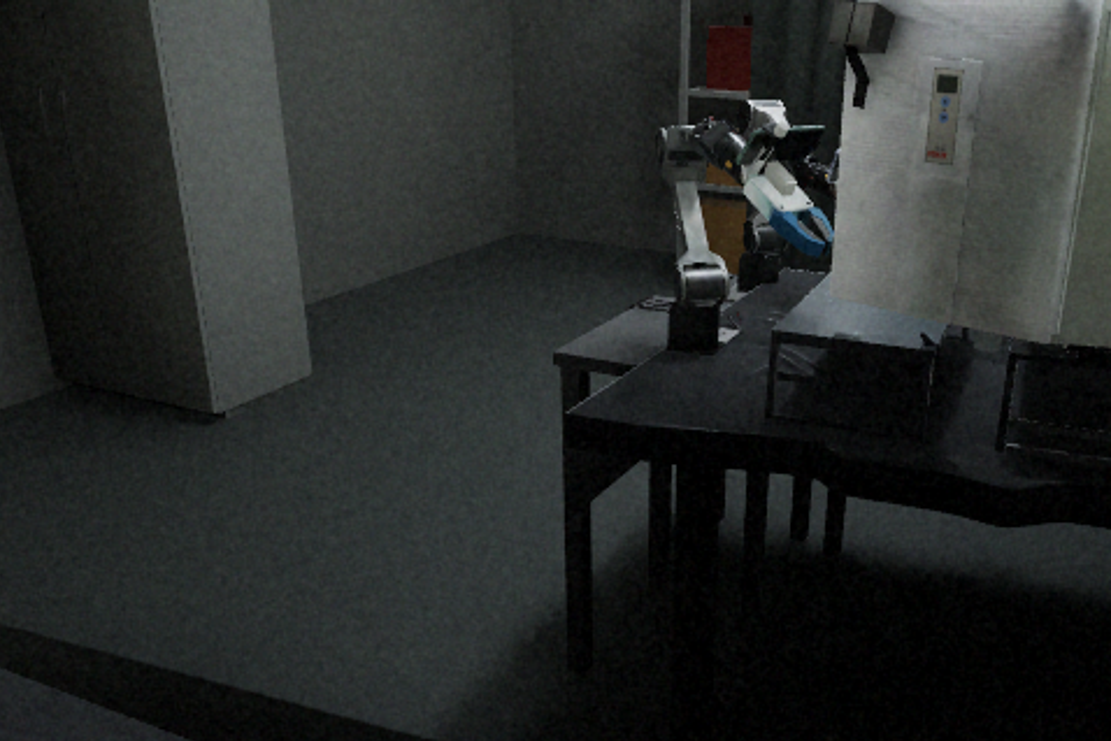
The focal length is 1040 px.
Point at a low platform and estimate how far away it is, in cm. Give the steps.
Pixel: (842, 326)
Endpoints: (771, 334), (929, 398)
Size in pixels = sqrt((929 - 771)**2 + (398 - 334)**2) = 170 px
True size ~ 25.6 cm
Distance from the camera = focal length * true size / size in pixels = 1040 * 25.6 / 170 = 156.6 cm
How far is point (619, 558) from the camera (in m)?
2.699
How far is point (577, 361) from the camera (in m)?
1.961
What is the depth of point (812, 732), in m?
2.078
